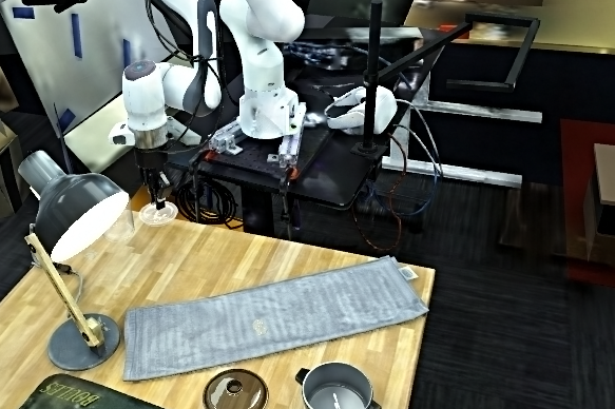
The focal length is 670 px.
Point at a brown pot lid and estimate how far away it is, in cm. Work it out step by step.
Location: (244, 397)
Opposite edges: (201, 397), (268, 397)
Span in the image = 268 - 201 = 67 px
Physical span ~ 12.6 cm
Distance = focal length * physical span / span in the image = 670 * 12.6 / 67 = 126.0 cm
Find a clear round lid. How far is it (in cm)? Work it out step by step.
Location: (154, 217)
Opposite edges: (139, 216), (178, 212)
Span in the image = sqrt((178 - 139)**2 + (216 - 212)**2) = 39 px
Physical span ~ 9.3 cm
Distance = focal length * physical span / span in the image = 670 * 9.3 / 39 = 159.8 cm
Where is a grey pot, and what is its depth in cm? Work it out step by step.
Location: (322, 391)
Opposite edges: (303, 408), (372, 390)
Span in the image = sqrt((372 - 303)**2 + (408 - 390)**2) = 71 px
Physical span ~ 12.8 cm
Distance = focal length * physical span / span in the image = 670 * 12.8 / 71 = 120.8 cm
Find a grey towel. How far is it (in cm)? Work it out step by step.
Location: (284, 307)
Opposite edges: (125, 347), (413, 288)
Span in the image = sqrt((413 - 125)**2 + (347 - 288)**2) = 294 px
Physical span ~ 62.4 cm
Distance = focal length * physical span / span in the image = 670 * 62.4 / 294 = 142.2 cm
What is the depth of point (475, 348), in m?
2.244
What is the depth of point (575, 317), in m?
2.328
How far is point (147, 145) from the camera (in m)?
1.473
